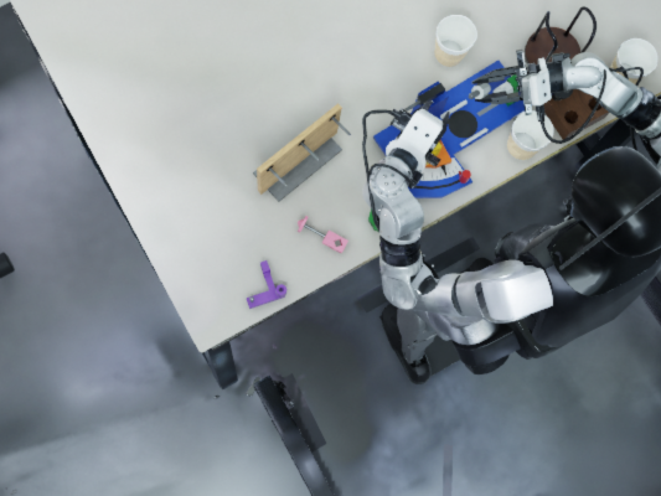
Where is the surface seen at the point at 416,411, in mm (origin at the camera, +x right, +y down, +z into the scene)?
(211, 402, 2433)

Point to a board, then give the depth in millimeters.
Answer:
[287, 172], 1744 millimeters

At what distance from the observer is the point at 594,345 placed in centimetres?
250.2

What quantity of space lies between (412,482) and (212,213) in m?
1.000

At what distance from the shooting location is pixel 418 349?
2247 millimetres

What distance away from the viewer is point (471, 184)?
5.797ft

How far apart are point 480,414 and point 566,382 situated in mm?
234

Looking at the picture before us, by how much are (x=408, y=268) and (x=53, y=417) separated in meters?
1.235

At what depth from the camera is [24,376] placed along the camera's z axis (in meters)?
2.396

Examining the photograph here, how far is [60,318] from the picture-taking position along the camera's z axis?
2437 millimetres

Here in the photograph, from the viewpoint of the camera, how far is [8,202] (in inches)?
98.56

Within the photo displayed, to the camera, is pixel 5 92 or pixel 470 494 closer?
pixel 470 494

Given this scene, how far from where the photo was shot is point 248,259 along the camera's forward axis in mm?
1707

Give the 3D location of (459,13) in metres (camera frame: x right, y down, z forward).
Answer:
(0.242, -0.441, 1.852)

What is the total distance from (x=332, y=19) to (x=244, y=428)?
41.51 inches

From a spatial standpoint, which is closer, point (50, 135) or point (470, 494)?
point (470, 494)

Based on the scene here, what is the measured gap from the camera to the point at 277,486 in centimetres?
236.7

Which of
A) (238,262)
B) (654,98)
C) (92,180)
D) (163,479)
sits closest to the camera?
(654,98)
